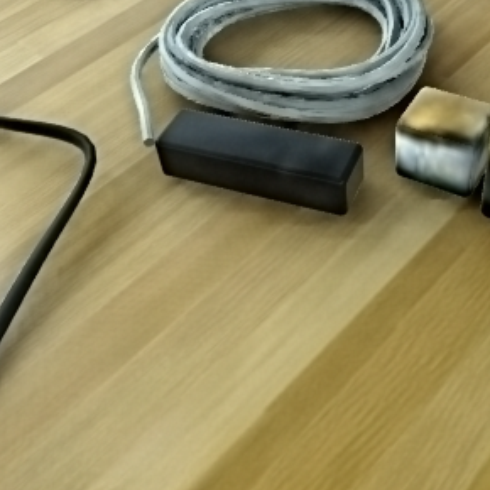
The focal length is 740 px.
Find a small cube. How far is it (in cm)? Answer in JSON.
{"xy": [443, 154], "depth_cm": 29.1}
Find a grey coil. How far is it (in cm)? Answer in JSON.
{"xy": [178, 53], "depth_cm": 35.3}
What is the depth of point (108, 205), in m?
0.32
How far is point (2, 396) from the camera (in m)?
0.26
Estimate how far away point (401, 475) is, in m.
0.23
